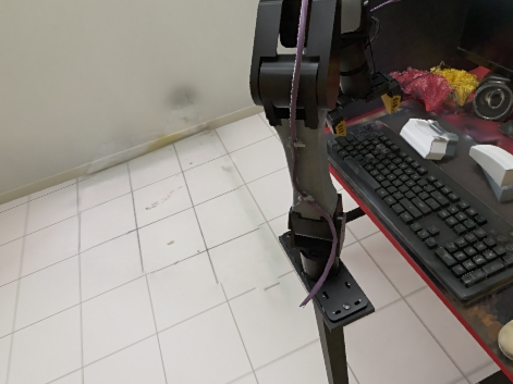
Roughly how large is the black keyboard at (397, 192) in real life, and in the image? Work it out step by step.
Actual span ≈ 44.4 cm
Edges: (330, 139), (509, 282)
Span in pixels = sqrt((509 - 330)^2 + (282 - 139)^2) = 229 px
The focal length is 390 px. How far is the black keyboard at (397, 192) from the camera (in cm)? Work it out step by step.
Distance from the camera = focal length * actual span / span in pixels = 390 * 44.4 / 229 = 75.6 cm
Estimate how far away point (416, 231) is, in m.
0.687
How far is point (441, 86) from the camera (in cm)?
91.8
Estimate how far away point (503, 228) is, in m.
0.662
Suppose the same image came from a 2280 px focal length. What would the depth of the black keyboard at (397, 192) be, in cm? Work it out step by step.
Distance from the camera = focal length * actual span / span in pixels = 2280 * 44.4 / 229 = 442.1 cm
